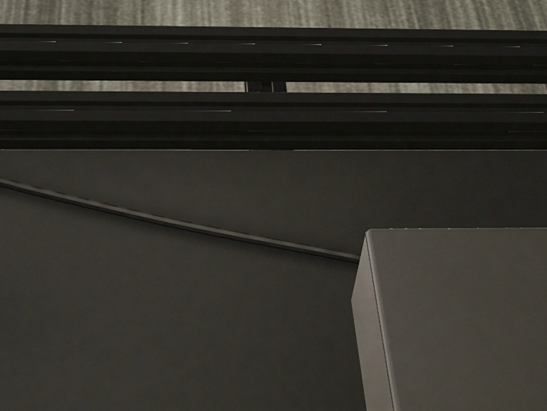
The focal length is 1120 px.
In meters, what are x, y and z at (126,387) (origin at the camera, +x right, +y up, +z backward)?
(-0.088, -0.109, -0.671)

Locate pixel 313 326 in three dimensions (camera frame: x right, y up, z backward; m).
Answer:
(0.025, -0.077, -0.710)

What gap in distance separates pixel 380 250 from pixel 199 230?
0.460 feet

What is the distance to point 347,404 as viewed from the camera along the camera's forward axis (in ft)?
2.212

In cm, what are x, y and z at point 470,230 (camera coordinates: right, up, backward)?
(12.0, -1.5, -68.0)

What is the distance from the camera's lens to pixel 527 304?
647 mm

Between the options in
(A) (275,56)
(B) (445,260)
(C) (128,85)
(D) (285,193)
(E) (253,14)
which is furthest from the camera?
(E) (253,14)

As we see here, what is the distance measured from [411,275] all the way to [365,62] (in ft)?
0.820

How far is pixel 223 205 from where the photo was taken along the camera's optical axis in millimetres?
770

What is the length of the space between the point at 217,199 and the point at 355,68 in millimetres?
170

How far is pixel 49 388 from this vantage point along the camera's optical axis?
0.666 meters

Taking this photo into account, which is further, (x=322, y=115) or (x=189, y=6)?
(x=189, y=6)

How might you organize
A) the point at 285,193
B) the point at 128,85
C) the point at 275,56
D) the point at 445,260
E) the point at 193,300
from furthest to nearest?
the point at 128,85 → the point at 275,56 → the point at 285,193 → the point at 193,300 → the point at 445,260

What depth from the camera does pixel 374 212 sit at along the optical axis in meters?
0.776

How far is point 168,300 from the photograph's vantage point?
2.344ft

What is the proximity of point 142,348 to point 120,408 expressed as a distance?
0.044m

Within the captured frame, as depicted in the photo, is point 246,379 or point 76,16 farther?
point 76,16

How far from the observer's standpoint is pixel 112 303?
71.0 cm

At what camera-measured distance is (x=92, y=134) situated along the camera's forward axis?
31.41 inches

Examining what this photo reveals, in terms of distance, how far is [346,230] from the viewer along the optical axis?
76.4 cm

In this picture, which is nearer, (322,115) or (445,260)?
(445,260)

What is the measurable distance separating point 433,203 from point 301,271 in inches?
4.52
